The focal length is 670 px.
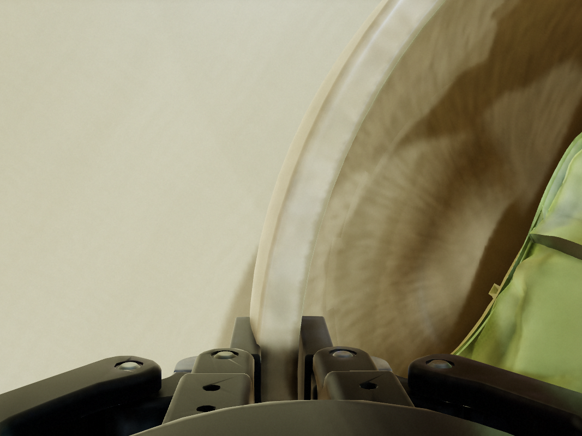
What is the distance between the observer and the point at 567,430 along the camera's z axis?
0.106 metres

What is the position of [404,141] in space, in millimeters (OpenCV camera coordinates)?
(42, -28, 252)

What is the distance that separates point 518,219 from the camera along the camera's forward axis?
0.290 meters

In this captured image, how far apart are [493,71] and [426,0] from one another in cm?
11.6

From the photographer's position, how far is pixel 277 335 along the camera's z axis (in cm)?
15.1

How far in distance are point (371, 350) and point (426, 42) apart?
118 mm

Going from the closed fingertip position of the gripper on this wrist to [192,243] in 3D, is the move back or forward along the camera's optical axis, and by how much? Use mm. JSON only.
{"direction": "forward", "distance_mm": 104}

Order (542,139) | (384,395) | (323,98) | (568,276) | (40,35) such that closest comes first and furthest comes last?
(384,395)
(323,98)
(568,276)
(40,35)
(542,139)

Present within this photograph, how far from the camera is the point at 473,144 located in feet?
0.905

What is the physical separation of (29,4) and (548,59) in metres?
0.204

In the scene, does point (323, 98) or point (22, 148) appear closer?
point (323, 98)

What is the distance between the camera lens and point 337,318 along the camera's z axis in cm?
24.6

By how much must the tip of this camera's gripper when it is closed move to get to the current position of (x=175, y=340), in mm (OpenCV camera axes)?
(-47, 17, 108)

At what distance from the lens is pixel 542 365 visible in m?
0.229

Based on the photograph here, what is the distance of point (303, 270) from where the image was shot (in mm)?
150

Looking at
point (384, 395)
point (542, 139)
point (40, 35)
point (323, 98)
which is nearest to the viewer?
point (384, 395)

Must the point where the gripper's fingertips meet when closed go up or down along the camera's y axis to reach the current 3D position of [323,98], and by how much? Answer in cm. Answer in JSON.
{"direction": "up", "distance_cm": 6.3}

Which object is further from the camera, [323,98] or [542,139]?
[542,139]

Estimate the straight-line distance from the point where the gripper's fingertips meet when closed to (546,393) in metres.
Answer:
0.081

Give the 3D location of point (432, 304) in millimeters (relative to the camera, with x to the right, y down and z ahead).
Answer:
(60, 37, 286)

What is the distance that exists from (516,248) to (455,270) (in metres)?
0.029

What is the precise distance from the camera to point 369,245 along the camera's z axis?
0.850 ft

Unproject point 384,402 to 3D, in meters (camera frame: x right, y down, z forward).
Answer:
(0.014, 0.027, 0.099)

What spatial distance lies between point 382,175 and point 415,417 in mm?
209

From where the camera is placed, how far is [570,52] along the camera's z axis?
10.26 inches

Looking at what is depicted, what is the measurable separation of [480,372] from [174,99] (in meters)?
0.189
